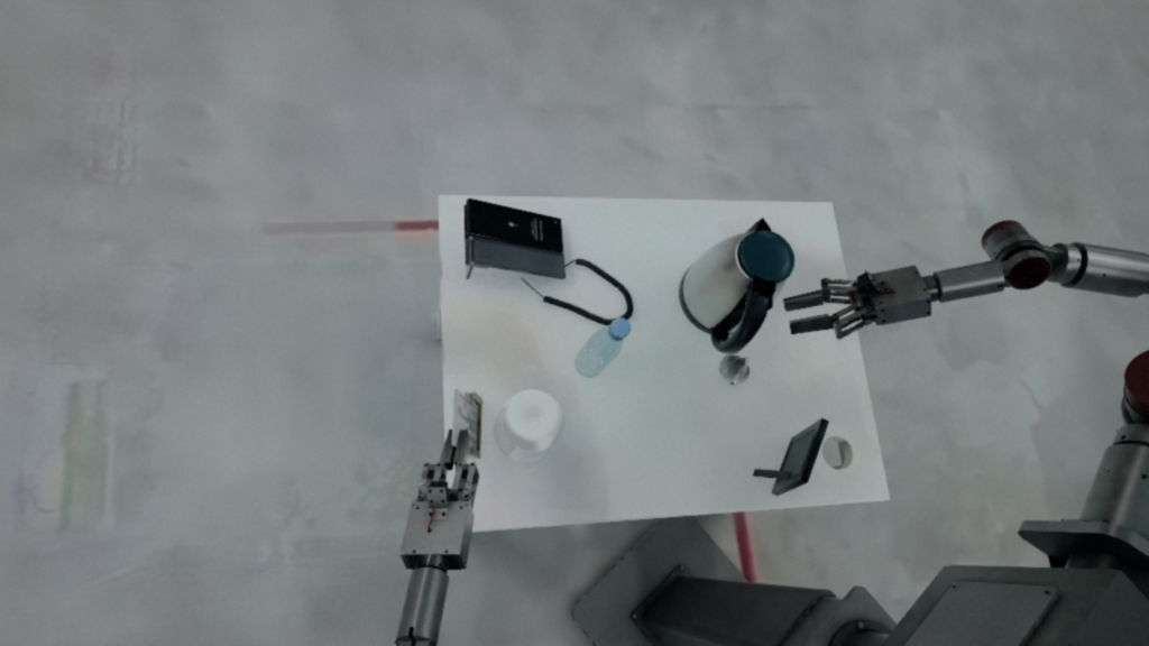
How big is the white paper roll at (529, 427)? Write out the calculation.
True span ≈ 10.4 cm
Edge pixels: (505, 402), (551, 449)
Apparent span = sqrt((551 - 505)^2 + (449 - 402)^2) = 66 px
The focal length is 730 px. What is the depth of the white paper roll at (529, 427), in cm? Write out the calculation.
Depth = focal length * true span / apparent span = 730 * 10.4 / 66 = 115.0 cm
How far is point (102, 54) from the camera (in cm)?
211.2
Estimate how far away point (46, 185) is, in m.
1.971
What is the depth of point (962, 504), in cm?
222.7
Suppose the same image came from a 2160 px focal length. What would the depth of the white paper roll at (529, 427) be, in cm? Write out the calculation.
Depth = focal length * true span / apparent span = 2160 * 10.4 / 66 = 340.4 cm
